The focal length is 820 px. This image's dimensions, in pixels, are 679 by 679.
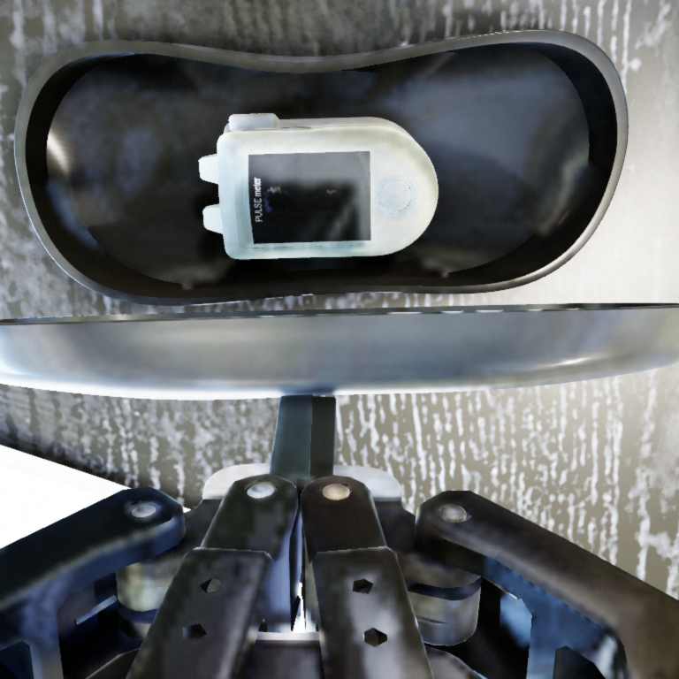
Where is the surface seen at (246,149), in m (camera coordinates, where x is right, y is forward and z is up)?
(-0.024, 0.210, 0.049)

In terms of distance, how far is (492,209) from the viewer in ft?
0.816

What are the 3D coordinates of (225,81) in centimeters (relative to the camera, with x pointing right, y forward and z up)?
(-3.3, 23.6, 7.4)

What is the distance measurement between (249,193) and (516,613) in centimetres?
12.8

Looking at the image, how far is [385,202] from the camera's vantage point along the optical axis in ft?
0.704

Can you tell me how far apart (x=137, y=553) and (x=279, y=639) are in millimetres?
29

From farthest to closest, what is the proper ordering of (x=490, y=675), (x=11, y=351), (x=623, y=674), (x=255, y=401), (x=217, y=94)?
1. (x=255, y=401)
2. (x=217, y=94)
3. (x=11, y=351)
4. (x=490, y=675)
5. (x=623, y=674)

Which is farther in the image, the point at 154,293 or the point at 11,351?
the point at 154,293

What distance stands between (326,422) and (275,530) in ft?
0.142

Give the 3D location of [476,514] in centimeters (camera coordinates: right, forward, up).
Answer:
(2.1, 12.8, -2.7)

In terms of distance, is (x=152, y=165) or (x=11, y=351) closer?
(x=11, y=351)

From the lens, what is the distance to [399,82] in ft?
0.778

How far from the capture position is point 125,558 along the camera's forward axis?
122 millimetres

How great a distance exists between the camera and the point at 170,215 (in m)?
0.249

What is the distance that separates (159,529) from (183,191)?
0.144 metres

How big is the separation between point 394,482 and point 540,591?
39 mm

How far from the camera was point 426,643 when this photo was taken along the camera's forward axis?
13.3 centimetres

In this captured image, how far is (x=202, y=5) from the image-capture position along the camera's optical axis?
233 mm

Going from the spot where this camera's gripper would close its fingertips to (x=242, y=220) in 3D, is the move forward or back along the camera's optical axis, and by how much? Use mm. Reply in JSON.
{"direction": "forward", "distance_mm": 35}

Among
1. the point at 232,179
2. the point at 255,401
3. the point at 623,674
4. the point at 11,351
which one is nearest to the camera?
the point at 623,674

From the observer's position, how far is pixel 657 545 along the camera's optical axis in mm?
299

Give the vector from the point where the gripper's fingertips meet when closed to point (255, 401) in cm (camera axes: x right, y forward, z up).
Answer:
(-2.2, 9.5, 0.0)

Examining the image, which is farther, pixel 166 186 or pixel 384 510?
pixel 166 186

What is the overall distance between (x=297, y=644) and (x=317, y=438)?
56mm

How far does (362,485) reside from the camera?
136 millimetres

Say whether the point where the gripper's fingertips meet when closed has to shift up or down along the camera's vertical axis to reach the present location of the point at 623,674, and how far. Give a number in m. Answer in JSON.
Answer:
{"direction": "down", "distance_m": 0.019}

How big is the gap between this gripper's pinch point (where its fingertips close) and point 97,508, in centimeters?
6.1
